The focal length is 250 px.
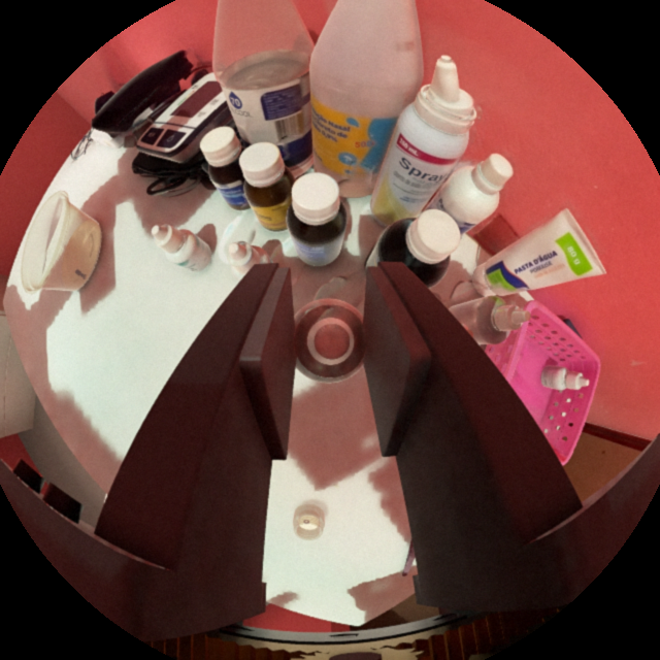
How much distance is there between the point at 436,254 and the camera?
11.9cm

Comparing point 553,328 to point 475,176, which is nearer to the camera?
point 475,176

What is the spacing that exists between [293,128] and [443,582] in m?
0.225

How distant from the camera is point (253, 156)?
0.419ft

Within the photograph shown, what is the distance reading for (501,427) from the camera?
2.0cm

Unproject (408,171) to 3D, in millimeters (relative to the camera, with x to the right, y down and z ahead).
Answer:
(50, -100, 131)

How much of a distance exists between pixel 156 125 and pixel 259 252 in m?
0.218

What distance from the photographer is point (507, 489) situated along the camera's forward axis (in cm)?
1.4

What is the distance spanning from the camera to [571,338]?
0.523ft

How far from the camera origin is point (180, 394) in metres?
0.024

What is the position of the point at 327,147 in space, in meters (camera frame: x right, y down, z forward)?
(-0.002, -0.132, 0.149)

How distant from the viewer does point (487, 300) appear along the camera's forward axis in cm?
15.3

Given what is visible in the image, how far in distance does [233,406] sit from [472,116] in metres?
0.162

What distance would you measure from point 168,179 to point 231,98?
154 millimetres

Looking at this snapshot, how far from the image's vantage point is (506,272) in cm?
16.2

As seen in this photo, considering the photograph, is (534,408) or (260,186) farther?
(534,408)

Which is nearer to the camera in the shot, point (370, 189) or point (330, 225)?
point (330, 225)
